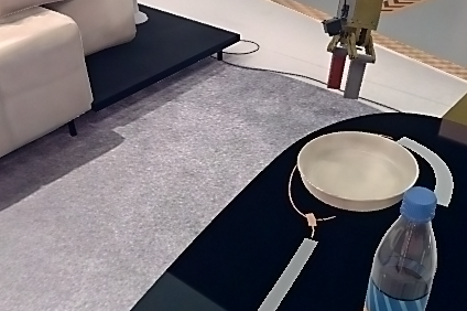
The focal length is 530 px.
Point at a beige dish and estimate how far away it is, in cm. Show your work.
Pixel: (338, 173)
Edge pixels: (299, 171), (418, 171)
Apparent span = 418 - 299 = 119 px
True span ≈ 19.2 cm
Depth = focal length * true span / apparent span = 530 * 19.2 / 119 = 85.5 cm
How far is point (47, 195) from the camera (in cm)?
149.9
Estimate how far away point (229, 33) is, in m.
2.129
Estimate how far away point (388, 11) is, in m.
2.569
